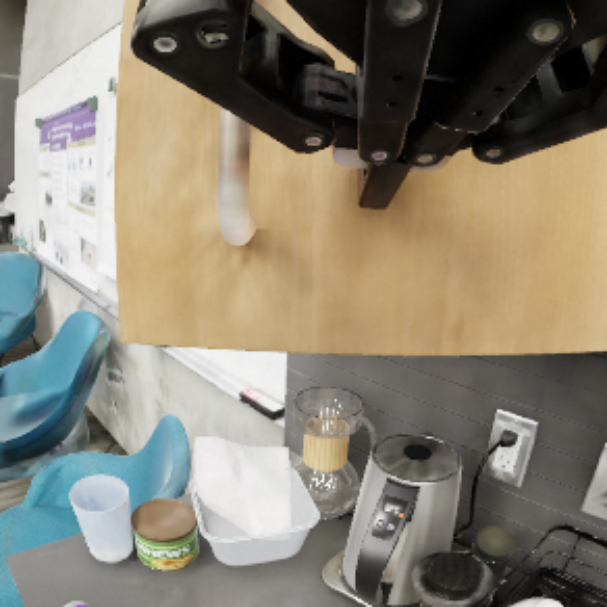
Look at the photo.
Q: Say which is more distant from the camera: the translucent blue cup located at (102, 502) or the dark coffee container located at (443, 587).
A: The translucent blue cup.
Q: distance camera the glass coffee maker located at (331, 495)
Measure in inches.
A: 29.5 in.
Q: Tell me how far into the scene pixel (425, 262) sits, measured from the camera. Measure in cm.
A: 18.1 cm.
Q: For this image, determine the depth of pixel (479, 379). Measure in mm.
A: 644 mm.
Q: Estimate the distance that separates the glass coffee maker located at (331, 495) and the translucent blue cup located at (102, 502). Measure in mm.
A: 370 mm.
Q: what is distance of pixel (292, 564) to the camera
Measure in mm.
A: 670 mm.
